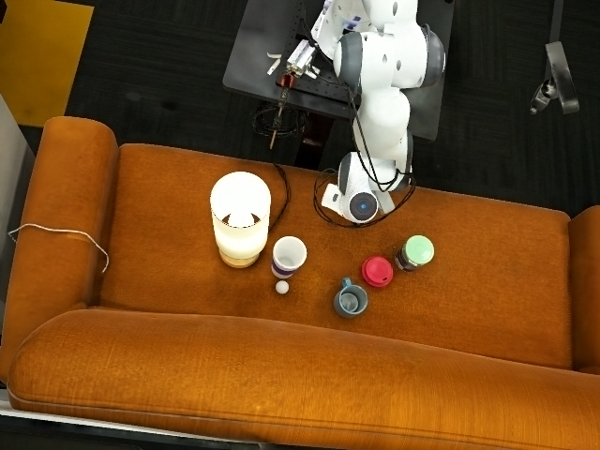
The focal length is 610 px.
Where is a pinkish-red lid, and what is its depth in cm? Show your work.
Pixel: (376, 270)
Opposite edges: (361, 271), (392, 271)
Span in pixels = 392 − 361 = 31 px
Actual span ≈ 9.2 cm
Depth = focal length × actual span / span in pixels = 610 × 9.2 / 31 = 181.0 cm
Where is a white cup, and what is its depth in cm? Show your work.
Pixel: (286, 247)
Opposite edges: (271, 257), (306, 257)
Span in pixels = 306 − 271 = 35 px
Actual span ≈ 9.3 cm
Depth = focal length × actual span / span in pixels = 610 × 9.3 / 35 = 162.1 cm
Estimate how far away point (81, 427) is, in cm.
102.4
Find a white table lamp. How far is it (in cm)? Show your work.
Pixel: (226, 195)
Opposite edges: (213, 219), (269, 219)
Span in pixels = 269 − 213 = 56 px
Actual span ≈ 13.4 cm
Depth = focal length × actual span / span in pixels = 610 × 13.4 / 56 = 146.0 cm
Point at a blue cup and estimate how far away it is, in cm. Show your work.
Pixel: (343, 303)
Opposite edges: (338, 313), (359, 286)
Span in pixels = √((359 − 338)² + (313 − 286)²) = 34 px
Actual span ≈ 10.1 cm
Depth = focal length × actual span / span in pixels = 610 × 10.1 / 34 = 181.2 cm
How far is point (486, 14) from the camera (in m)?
2.892
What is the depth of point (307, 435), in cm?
125.0
